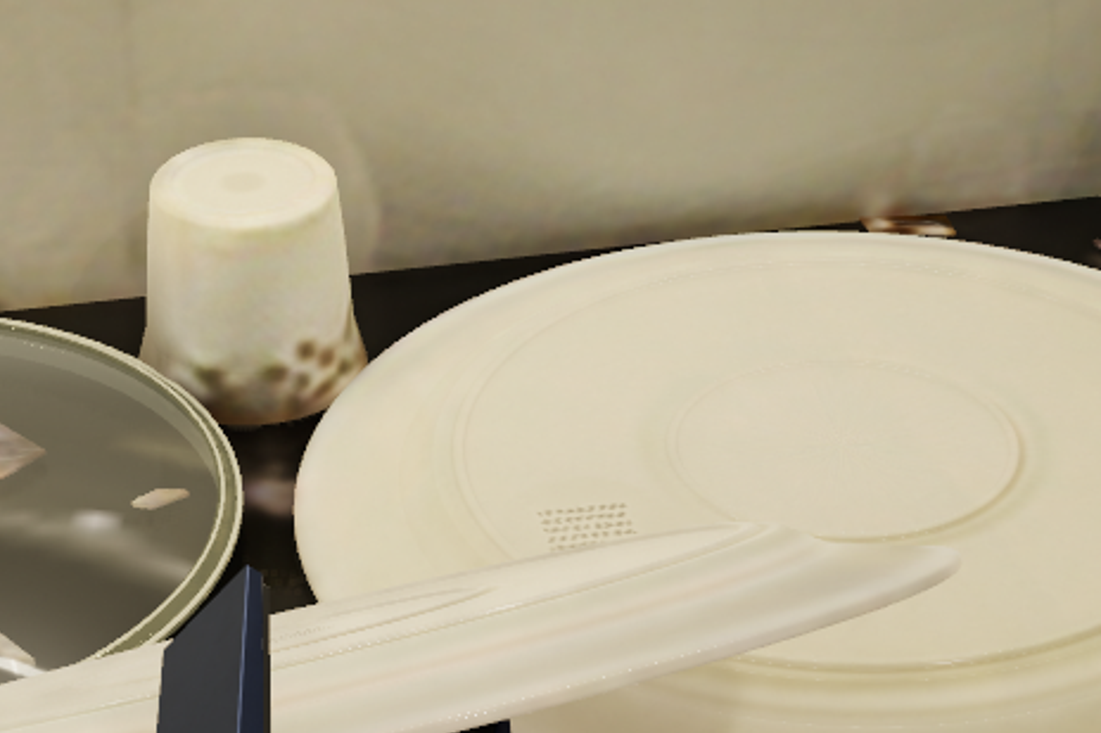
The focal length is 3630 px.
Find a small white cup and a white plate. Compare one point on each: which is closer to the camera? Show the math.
Small white cup: pixel (255, 361), depth ≈ 108.4 cm
White plate: pixel (319, 667), depth ≈ 71.1 cm
Compare the depths: 71.1 < 108.4
Closer: white plate
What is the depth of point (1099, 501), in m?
0.998
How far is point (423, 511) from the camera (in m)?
1.021
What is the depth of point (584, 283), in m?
1.132
